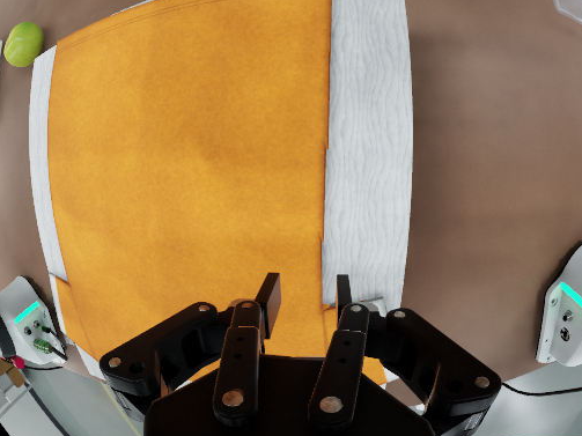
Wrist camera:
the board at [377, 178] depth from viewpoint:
18.5 centimetres
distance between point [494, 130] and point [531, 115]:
6.8 centimetres
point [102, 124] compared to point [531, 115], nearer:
point [102, 124]
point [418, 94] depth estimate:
25.2 centimetres
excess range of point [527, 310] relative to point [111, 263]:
5.6 centimetres
